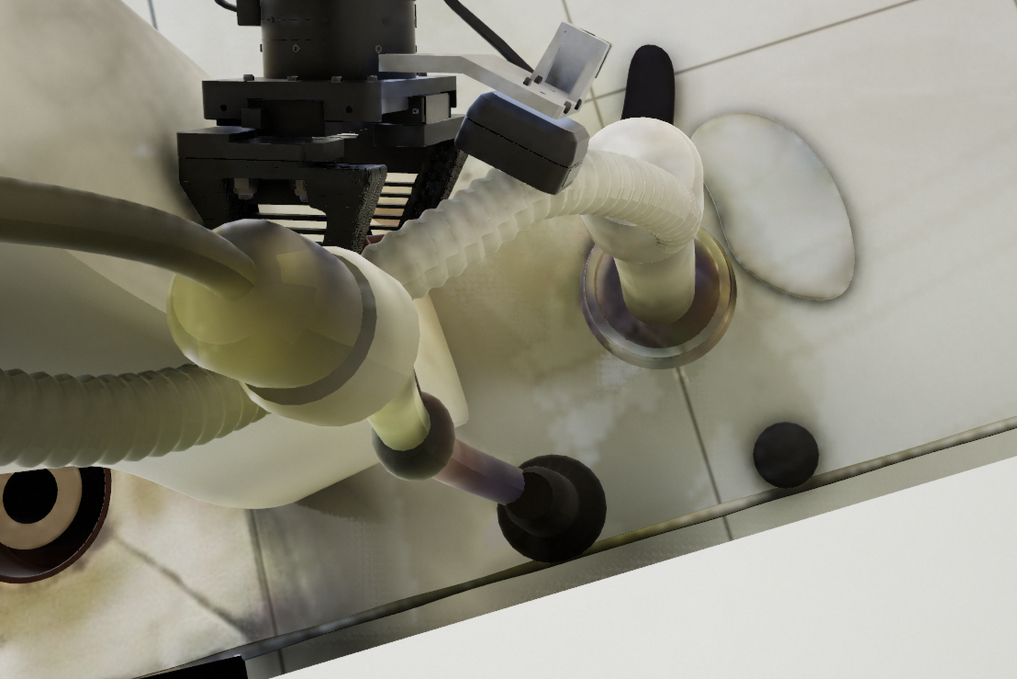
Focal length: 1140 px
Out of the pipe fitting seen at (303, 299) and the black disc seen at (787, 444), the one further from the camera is the black disc.
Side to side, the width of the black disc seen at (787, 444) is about 4.0cm.
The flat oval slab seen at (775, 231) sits 76.1cm from the camera.
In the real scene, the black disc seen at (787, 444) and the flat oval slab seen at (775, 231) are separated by 14.2cm, point to point.
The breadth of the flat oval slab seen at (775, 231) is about 8.1cm.
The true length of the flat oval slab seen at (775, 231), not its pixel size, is 13.8cm.
